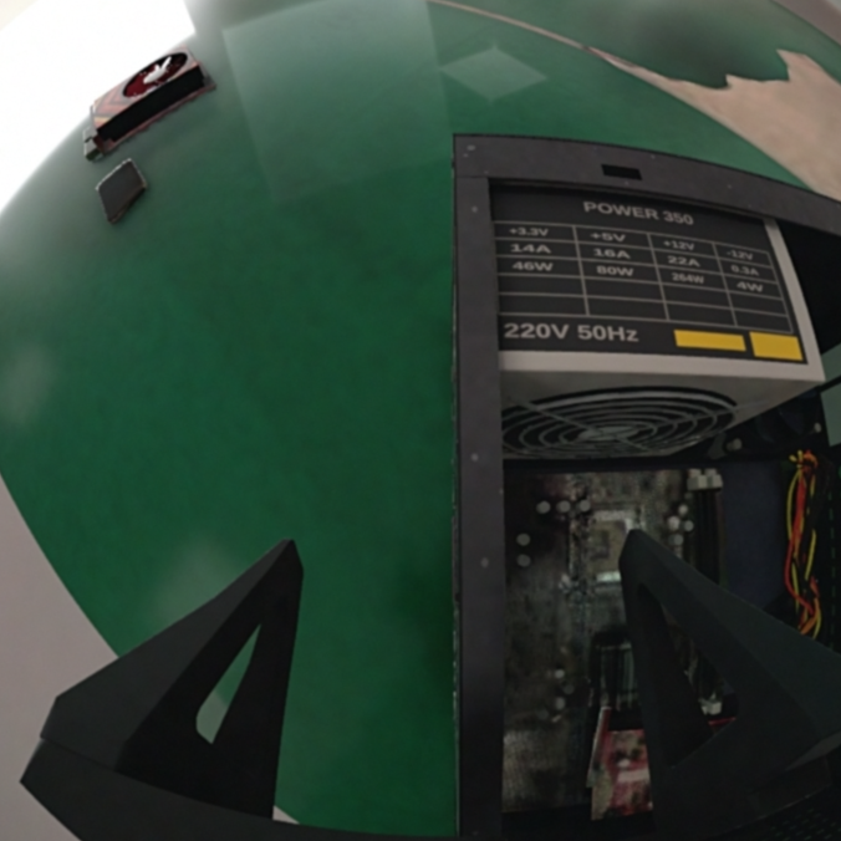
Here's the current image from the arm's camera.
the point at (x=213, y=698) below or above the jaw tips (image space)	below
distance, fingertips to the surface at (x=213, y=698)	27 centimeters
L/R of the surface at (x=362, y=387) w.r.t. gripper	left
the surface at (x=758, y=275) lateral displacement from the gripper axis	right by 11 centimeters
